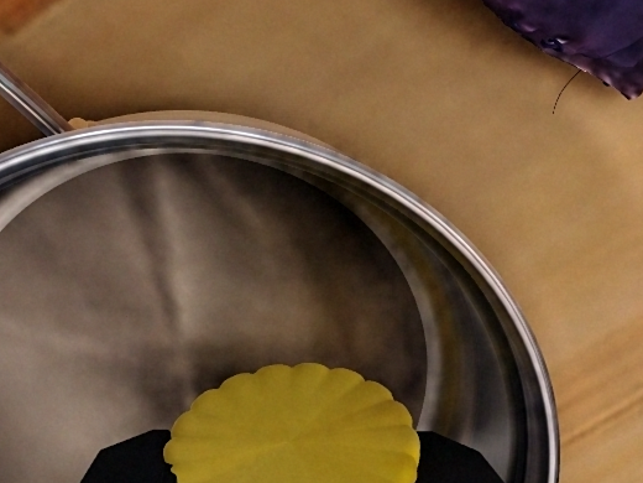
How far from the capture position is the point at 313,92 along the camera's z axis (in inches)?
6.05

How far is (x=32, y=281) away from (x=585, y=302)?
0.083 meters

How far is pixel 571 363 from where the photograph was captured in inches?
6.80

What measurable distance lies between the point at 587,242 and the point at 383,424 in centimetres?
4.6

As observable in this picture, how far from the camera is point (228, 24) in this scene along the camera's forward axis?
0.149 m

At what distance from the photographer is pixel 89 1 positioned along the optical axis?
14.7 centimetres

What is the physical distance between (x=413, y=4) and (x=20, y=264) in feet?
0.221

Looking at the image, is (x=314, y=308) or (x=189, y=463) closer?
(x=189, y=463)

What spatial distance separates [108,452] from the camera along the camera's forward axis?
141 millimetres

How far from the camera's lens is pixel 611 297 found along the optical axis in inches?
6.65

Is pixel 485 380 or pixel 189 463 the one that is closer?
pixel 189 463

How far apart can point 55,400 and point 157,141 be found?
0.061 metres

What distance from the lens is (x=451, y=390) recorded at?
0.170 metres

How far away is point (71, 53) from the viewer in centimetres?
14.9

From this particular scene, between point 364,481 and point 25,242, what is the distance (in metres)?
0.061

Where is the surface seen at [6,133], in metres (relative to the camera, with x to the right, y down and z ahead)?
(-0.044, -0.015, 0.153)

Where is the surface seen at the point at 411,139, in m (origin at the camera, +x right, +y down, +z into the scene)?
(0.013, -0.015, 0.157)

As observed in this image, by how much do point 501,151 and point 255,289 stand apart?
0.135 feet

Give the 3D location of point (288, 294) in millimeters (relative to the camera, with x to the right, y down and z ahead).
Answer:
(-5, 8, 163)

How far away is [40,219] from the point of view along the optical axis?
6.15 inches
